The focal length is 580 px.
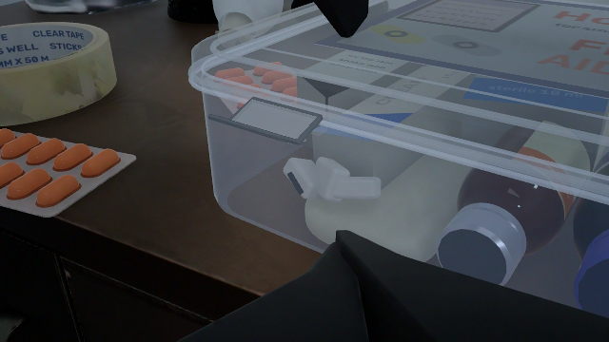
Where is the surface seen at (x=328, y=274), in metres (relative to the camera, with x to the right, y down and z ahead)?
(0.003, 0.014, 0.081)

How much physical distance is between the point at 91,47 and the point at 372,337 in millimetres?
252

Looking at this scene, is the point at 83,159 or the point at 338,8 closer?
the point at 338,8

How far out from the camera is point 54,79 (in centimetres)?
26.2

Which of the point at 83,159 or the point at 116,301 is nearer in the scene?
the point at 116,301

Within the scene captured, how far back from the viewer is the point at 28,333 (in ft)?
0.839

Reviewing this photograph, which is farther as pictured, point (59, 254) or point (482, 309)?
point (59, 254)

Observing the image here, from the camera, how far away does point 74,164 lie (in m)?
0.223

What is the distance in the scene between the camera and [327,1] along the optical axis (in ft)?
0.525

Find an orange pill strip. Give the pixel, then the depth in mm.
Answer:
(28, 157), 225 mm

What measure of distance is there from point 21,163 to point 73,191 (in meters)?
0.037

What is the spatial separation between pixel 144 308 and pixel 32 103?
12.1cm

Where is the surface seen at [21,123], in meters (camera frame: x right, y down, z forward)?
(-0.128, -0.021, 0.262)

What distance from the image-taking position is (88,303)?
0.215 metres

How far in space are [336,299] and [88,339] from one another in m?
0.192

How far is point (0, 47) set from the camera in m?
0.320

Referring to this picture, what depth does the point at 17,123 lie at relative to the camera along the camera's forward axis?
0.856 feet

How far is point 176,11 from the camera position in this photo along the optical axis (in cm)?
42.0
